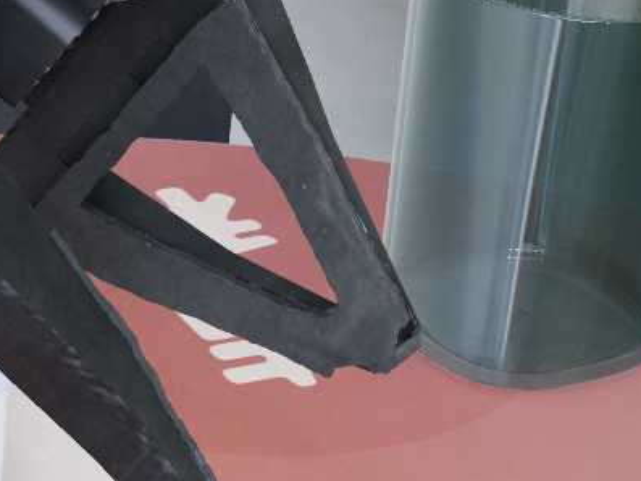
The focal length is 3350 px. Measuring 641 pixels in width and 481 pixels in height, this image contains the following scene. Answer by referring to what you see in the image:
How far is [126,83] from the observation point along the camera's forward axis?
1.818 ft

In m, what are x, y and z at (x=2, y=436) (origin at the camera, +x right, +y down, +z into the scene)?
(-0.062, 0.039, 0.658)

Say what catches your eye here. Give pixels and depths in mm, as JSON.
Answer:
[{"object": "clear cup", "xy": [491, 136], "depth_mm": 709}]

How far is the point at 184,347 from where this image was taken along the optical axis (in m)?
0.738

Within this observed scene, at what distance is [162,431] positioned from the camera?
459mm

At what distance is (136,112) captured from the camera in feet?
1.813

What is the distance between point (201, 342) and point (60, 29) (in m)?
0.251

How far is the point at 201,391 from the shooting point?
2.366 feet

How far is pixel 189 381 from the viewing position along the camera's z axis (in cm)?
72.4

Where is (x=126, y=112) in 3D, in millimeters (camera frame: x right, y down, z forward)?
(-32, -21, 553)

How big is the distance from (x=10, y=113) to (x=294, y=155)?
0.543 m

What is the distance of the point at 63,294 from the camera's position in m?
0.450

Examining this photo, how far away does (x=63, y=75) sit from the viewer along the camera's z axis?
0.557m
